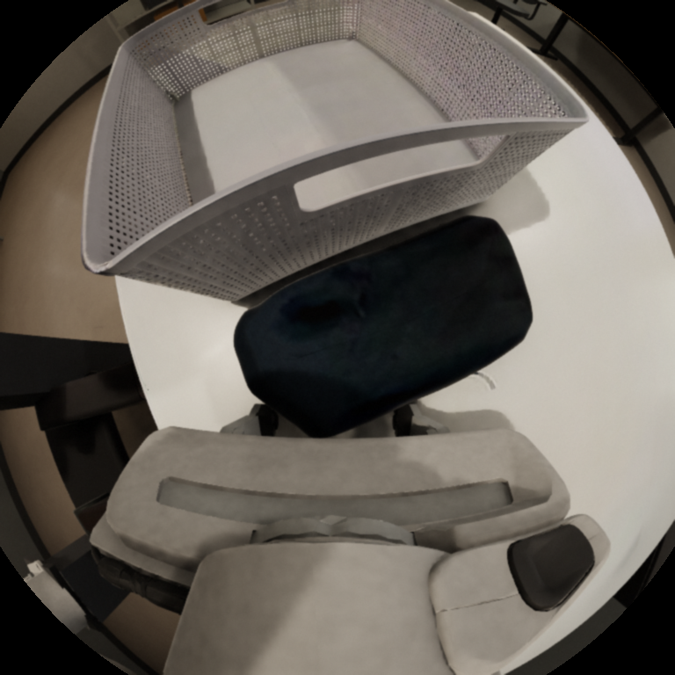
Looking at the surface at [324, 150] and the black pencil case near [301, 349], the one further back is the black pencil case near [301, 349].
The offset in depth of the grey container near [352, 168] relative to the surface at [237, 198] is 0.118 m.
The 3D distance between the black pencil case near [301, 349] and the grey container near [352, 168] comes to 0.161 m.
The surface at [237, 198] lies at a distance from the surface at [261, 220] of about 0.025 m.
The depth of the surface at [344, 339] is 0.137 m.
From the lens, the surface at [515, 340] is about 0.150 m away.
